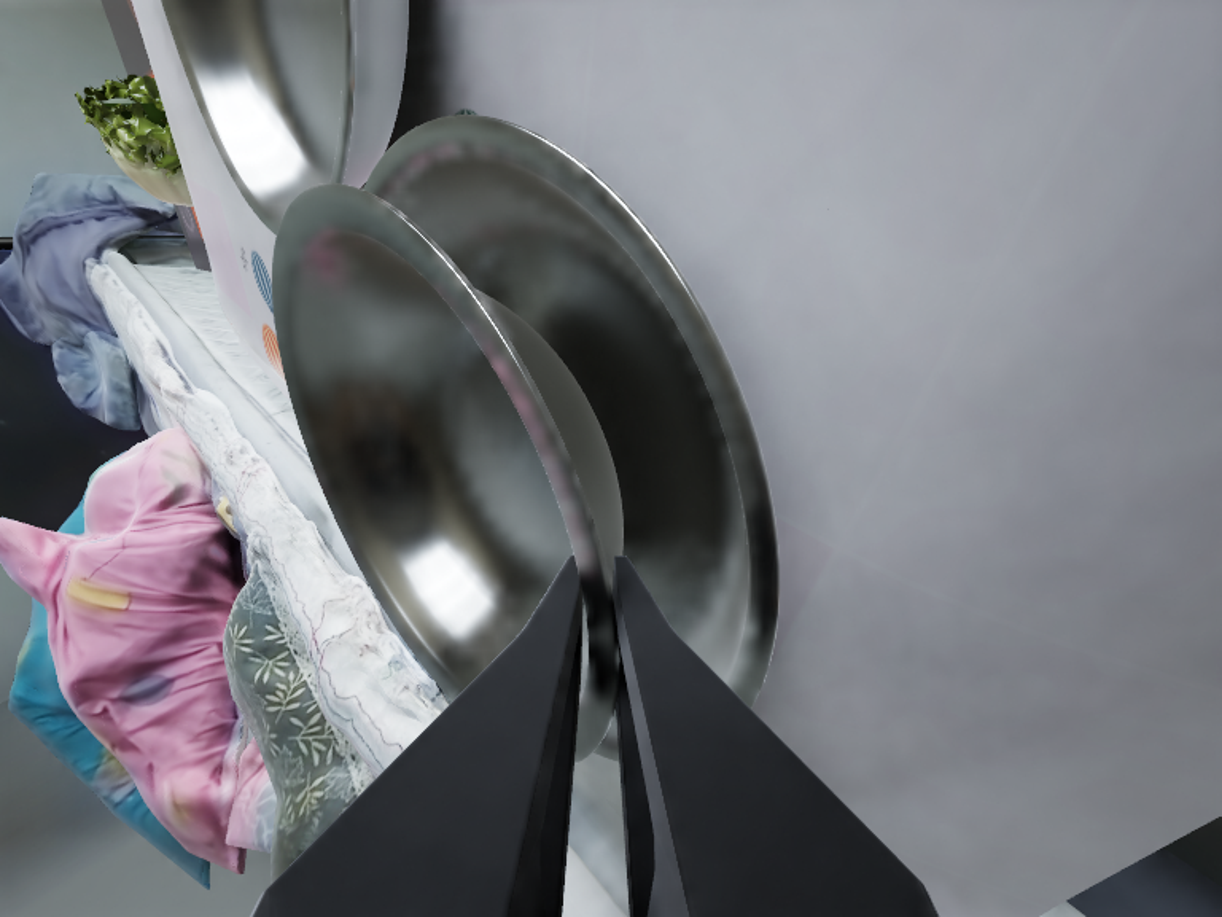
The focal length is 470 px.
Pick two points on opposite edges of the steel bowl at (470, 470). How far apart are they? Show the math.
Real span ≈ 13.0 cm
Edge pixels: (323, 183), (601, 740)
Span in pixels = sqrt((601 - 323)^2 + (740 - 183)^2) = 623 px
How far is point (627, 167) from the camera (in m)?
0.113
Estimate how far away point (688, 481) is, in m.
0.131
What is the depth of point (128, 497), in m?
0.694
